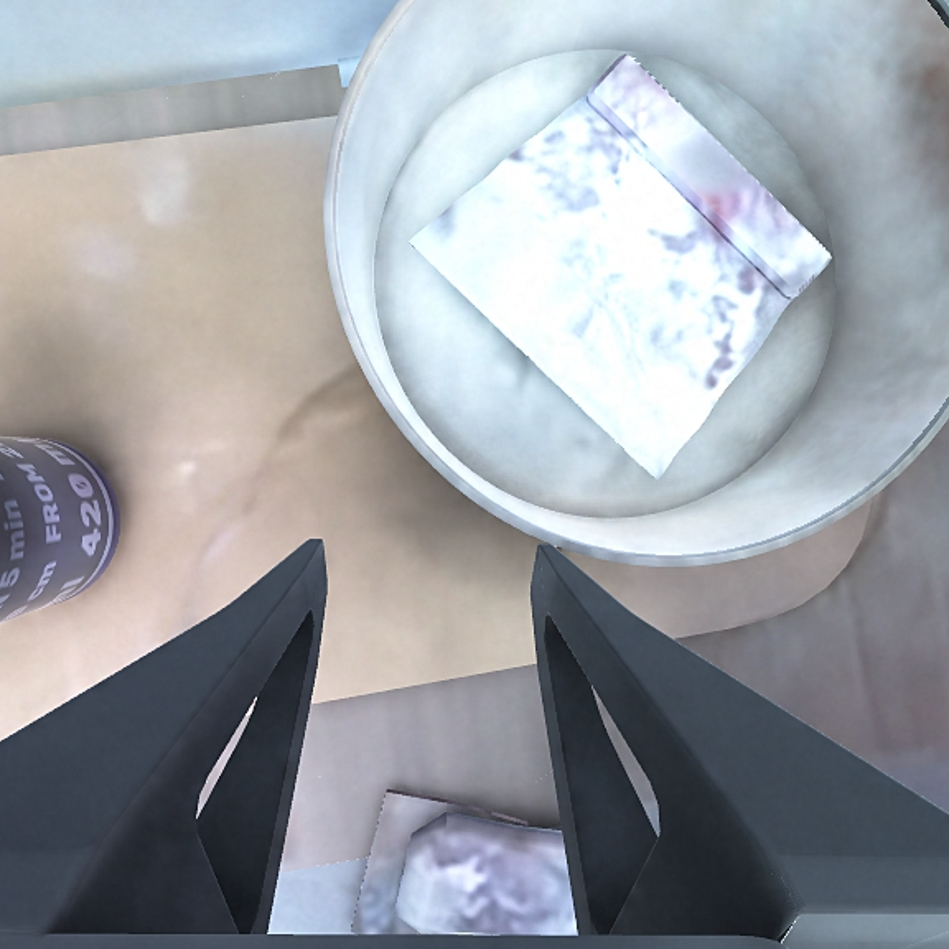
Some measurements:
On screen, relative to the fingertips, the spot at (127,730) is lower.
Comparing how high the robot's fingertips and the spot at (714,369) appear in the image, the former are lower.
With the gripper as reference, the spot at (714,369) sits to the right.
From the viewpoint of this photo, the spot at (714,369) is 19.8 cm away.
